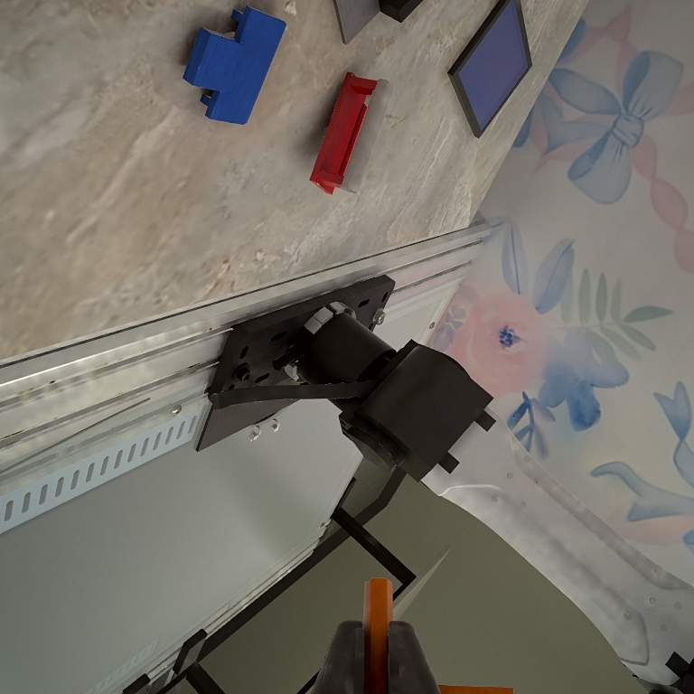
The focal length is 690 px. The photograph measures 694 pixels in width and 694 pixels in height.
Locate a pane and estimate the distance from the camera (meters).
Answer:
[470,73], 0.488 meters

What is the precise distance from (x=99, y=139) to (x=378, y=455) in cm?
27.3

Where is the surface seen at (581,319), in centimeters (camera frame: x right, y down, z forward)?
(25.2, -3.0, 74.1)

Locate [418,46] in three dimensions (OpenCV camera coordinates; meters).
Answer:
(0.044, -0.186, 0.426)

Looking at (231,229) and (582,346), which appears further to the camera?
(582,346)

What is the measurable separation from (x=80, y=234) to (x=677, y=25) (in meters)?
0.569

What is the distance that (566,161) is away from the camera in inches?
27.78

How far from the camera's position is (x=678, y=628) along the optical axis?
42.9 centimetres

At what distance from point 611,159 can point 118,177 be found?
53.2 centimetres

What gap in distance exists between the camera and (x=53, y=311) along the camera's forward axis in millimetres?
326

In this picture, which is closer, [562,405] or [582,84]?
[582,84]

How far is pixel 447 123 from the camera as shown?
52.1cm

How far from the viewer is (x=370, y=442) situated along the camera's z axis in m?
0.470

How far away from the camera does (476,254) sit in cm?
78.7

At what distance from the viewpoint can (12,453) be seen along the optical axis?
1.212 feet

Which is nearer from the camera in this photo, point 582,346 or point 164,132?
point 164,132

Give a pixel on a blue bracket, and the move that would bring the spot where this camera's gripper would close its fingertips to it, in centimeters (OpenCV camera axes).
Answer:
[249, 61], offset (-4.7, -17.0, 21.1)

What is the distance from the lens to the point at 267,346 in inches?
19.32

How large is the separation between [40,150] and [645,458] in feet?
2.219
